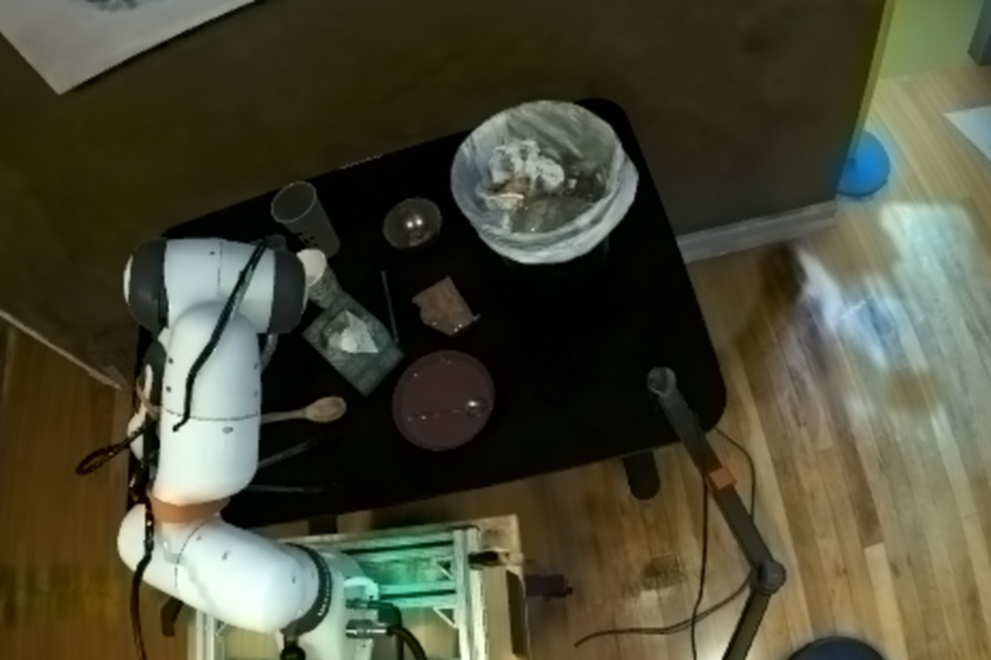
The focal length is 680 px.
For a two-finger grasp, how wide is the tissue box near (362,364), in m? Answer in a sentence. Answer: From the image, the width of the tissue box near (362,364) is estimated at 0.111 metres.
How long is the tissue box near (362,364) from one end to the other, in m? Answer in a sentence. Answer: End to end, the tissue box near (362,364) spans about 0.162 metres.
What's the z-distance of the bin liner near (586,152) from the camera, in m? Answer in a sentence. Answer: In camera coordinates, the bin liner near (586,152) has a depth of 1.115 metres.
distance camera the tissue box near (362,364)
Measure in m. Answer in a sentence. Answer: The picture puts the tissue box near (362,364) at a depth of 1.194 metres.
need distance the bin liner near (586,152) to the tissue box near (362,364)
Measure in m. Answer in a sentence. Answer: The Euclidean distance from the bin liner near (586,152) to the tissue box near (362,364) measures 0.534 metres.
